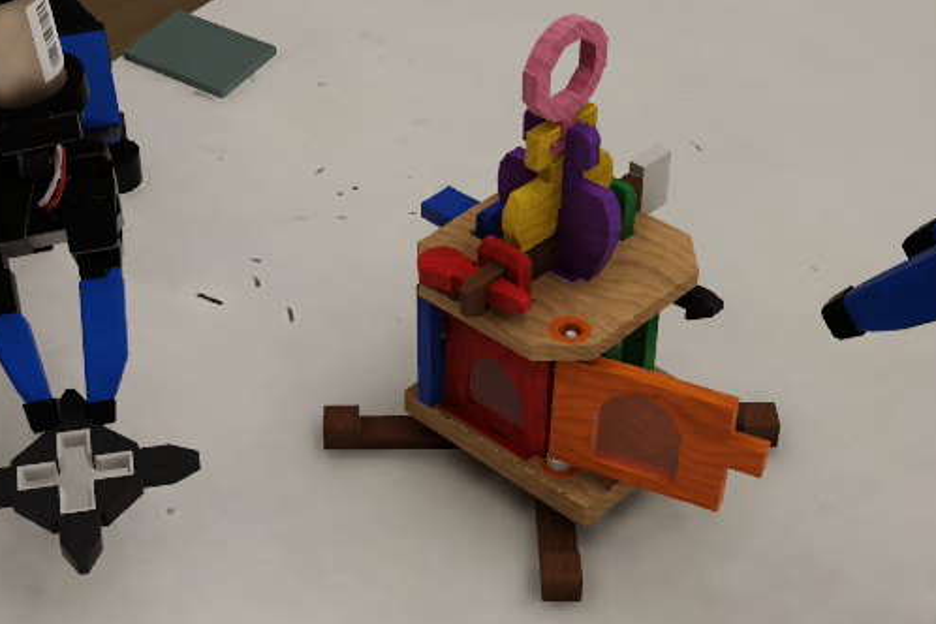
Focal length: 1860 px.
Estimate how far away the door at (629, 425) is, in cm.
64.8
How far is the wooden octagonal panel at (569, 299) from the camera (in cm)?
70.1
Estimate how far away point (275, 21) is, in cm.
100.1
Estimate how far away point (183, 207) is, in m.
0.87
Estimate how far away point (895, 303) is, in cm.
53.1
